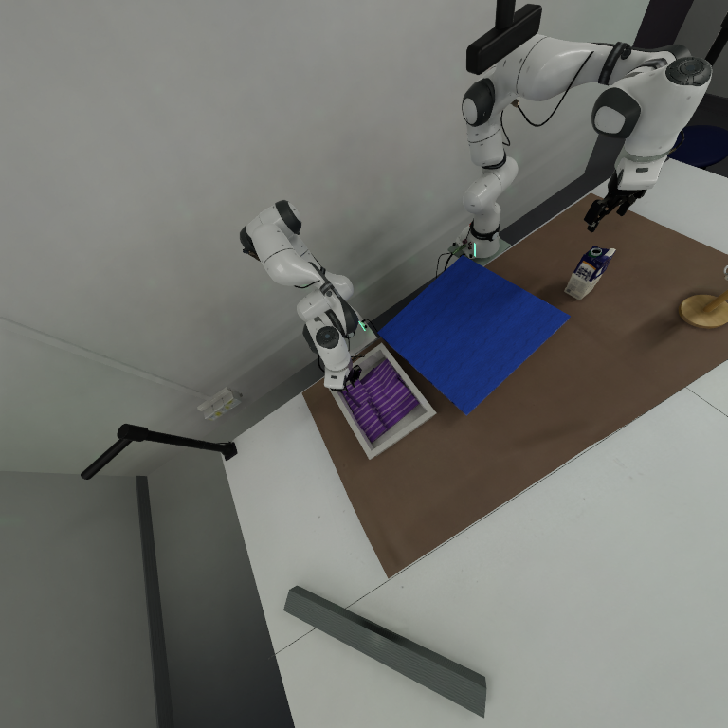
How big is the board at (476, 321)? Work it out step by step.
Physical size ≈ 50.1 cm
Endpoints: (421, 374), (515, 285)
Size in the image = sqrt((515 - 421)^2 + (374 - 285)^2) = 129 px
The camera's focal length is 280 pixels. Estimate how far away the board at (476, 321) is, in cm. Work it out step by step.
Depth = focal length * physical size / size in the image = 280 * 50.1 / 129 = 108.7 cm
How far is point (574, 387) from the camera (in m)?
0.979
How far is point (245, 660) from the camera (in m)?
1.614
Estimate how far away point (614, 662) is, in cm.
71.4
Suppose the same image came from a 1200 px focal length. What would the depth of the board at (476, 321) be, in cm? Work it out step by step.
Depth = focal length * physical size / size in the image = 1200 * 50.1 / 129 = 466.0 cm
